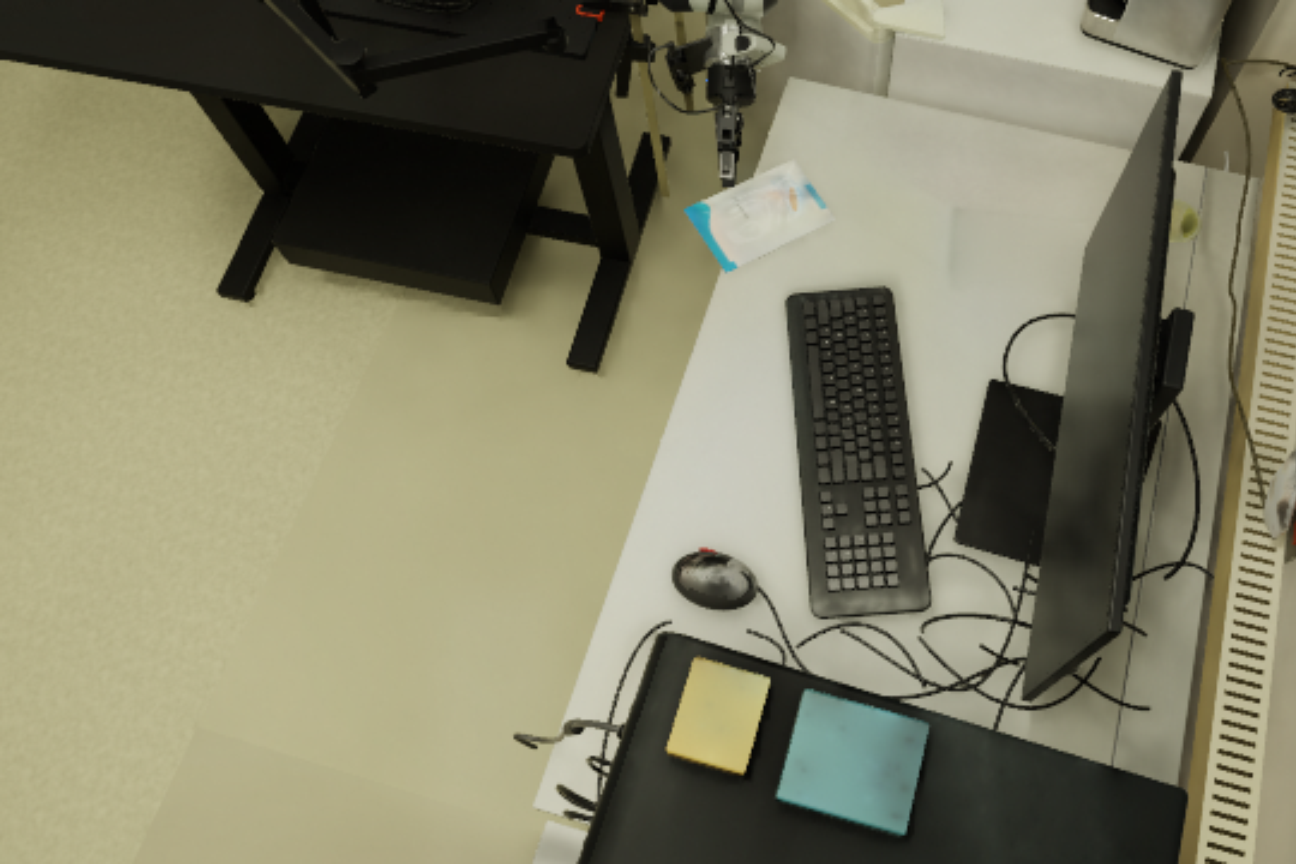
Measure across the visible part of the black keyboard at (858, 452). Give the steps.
True span ~ 15.6 cm
Edges: (797, 457), (911, 448)
Apparent span = sqrt((911 - 797)**2 + (457 - 448)**2) = 114 px
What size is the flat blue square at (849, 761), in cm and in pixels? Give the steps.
True span ~ 10.3 cm
Edges: (790, 744), (916, 780)
Apparent span = sqrt((916 - 790)**2 + (780 - 744)**2) = 131 px
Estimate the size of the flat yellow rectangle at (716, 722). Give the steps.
True span ~ 8.0 cm
Edges: (704, 765), (733, 667)
Apparent span = sqrt((733 - 704)**2 + (765 - 667)**2) = 102 px
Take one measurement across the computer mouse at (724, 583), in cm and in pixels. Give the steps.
True span ~ 11.5 cm
Edges: (672, 566), (755, 594)
Apparent span = sqrt((755 - 672)**2 + (594 - 566)**2) = 88 px
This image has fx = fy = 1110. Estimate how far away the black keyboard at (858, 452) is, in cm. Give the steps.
Depth = focal length * true span / apparent span = 1110 * 15.6 / 114 = 151.9 cm
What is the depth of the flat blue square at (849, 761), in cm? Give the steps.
Depth = focal length * true span / apparent span = 1110 * 10.3 / 131 = 87.3 cm
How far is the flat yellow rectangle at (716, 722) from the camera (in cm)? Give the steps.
Depth = focal length * true span / apparent span = 1110 * 8.0 / 102 = 87.1 cm
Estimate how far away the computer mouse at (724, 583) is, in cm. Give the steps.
Depth = focal length * true span / apparent span = 1110 * 11.5 / 88 = 145.1 cm
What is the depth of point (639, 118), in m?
2.66
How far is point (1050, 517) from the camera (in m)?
1.29
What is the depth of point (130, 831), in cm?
203.1
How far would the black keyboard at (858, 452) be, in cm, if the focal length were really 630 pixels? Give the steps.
Depth = focal length * true span / apparent span = 630 * 15.6 / 114 = 86.2 cm
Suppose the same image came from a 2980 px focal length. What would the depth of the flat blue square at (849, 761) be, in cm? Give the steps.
Depth = focal length * true span / apparent span = 2980 * 10.3 / 131 = 234.3 cm
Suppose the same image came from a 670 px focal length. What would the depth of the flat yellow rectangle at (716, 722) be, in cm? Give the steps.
Depth = focal length * true span / apparent span = 670 * 8.0 / 102 = 52.5 cm
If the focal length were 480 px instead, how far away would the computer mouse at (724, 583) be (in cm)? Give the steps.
Depth = focal length * true span / apparent span = 480 * 11.5 / 88 = 62.7 cm
